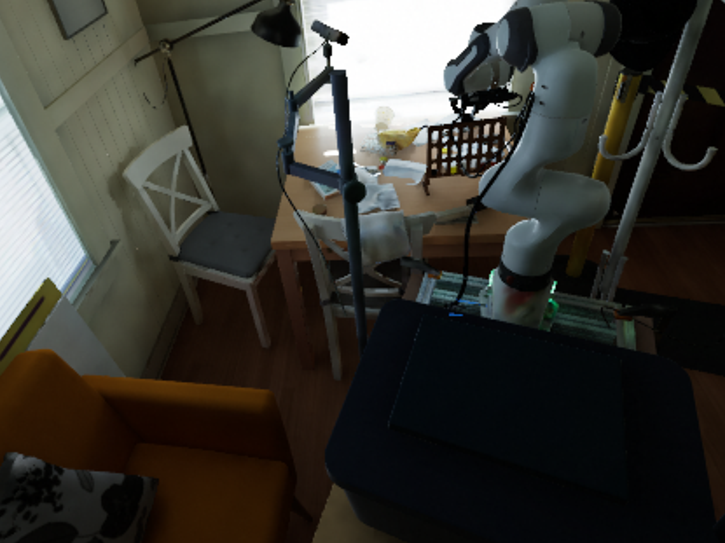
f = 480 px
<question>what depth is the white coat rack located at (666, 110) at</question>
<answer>1.46 meters.</answer>
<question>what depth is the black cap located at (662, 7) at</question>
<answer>1.21 meters.</answer>
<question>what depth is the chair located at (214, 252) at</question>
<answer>2.03 meters.</answer>
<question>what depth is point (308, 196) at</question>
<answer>1.84 meters.</answer>
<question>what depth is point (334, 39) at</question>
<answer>1.18 meters.</answer>
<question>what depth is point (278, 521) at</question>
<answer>1.29 meters.</answer>
